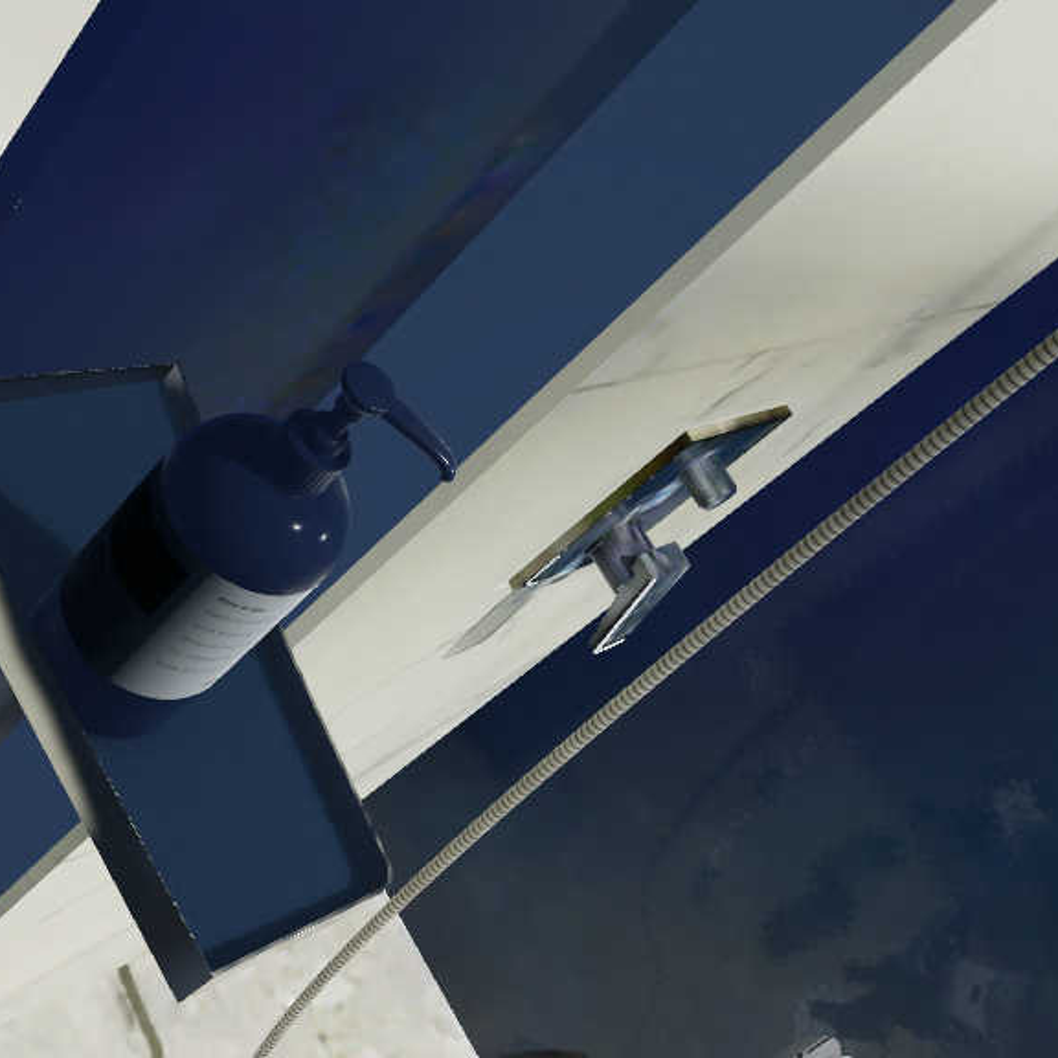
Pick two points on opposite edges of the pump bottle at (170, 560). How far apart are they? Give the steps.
Actual size ≈ 7.0 cm
Opposite edges: (117, 507), (254, 644)
Apparent size = √((254 - 117)² + (644 - 507)²) = 194 px
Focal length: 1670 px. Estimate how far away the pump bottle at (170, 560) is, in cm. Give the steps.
Depth = focal length × actual size / apparent size = 1670 × 7.0 / 194 = 60.3 cm
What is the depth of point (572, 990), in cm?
195.8
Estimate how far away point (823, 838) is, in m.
1.706
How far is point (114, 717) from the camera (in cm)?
64.0
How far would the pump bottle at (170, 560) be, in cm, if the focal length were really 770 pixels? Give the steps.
Depth = focal length × actual size / apparent size = 770 × 7.0 / 194 = 27.8 cm
